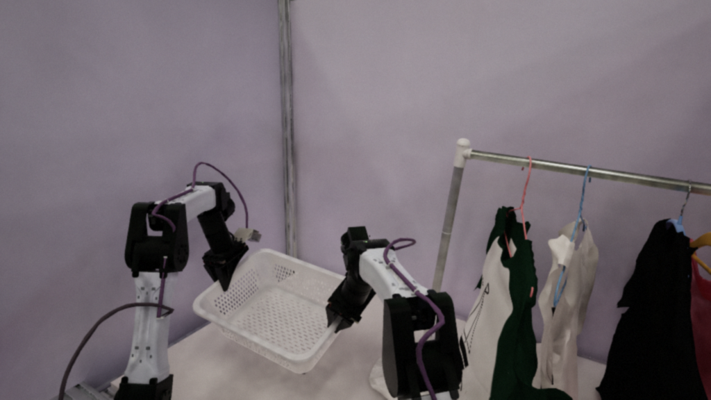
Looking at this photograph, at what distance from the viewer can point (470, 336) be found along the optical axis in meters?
0.922

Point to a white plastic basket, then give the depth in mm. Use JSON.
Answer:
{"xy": [267, 270], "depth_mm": 1146}

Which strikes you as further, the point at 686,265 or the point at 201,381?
the point at 201,381

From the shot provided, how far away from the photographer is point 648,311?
2.272 ft

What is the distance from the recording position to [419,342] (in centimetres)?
47.5

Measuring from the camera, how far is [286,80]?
1.318 metres

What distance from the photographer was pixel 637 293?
33.74 inches

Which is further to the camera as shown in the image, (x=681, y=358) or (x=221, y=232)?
(x=221, y=232)

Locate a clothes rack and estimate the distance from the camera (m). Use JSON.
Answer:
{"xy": [455, 187], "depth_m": 0.902}

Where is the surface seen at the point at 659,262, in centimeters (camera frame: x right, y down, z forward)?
(52.8, 10.9, 70.0)

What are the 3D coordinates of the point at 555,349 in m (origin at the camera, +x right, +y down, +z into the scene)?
(0.526, 0.394, 1.061)

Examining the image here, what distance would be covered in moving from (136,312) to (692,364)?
856 mm

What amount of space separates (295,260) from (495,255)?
514mm

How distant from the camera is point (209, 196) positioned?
3.018 ft

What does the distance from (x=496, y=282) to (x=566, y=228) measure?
191 mm

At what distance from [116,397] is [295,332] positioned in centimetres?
40.5

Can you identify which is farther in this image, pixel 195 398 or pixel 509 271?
pixel 195 398

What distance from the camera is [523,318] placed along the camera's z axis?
67.1cm

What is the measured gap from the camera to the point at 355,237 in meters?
0.816

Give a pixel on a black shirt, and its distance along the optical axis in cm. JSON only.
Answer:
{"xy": [662, 357], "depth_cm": 58.4}
